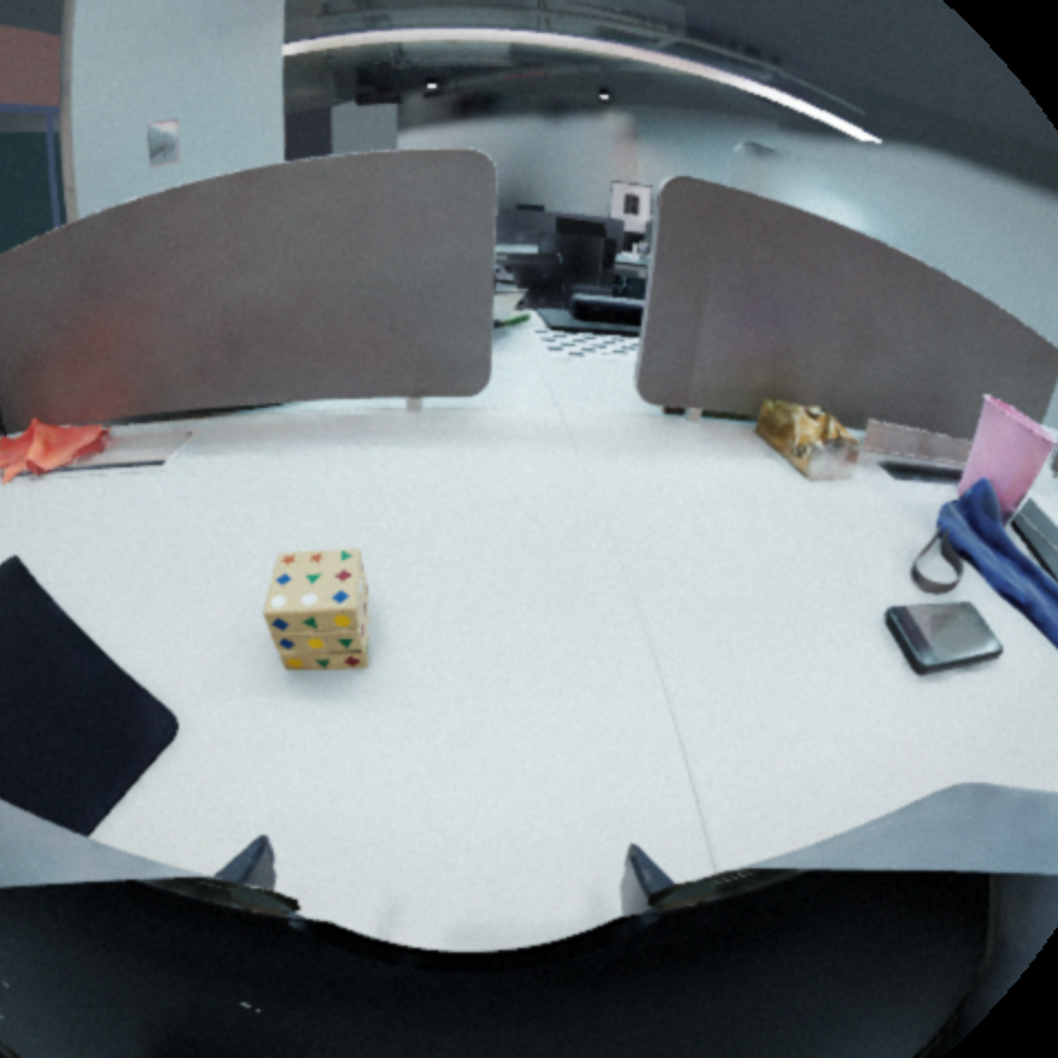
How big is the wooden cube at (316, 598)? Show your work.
Real span ≈ 7.8 cm
Opposite edges: (316, 551), (316, 669)
Span in the image = 669 − 551 = 118 px
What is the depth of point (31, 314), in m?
0.494
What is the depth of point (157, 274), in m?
0.496
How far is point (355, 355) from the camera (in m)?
0.592
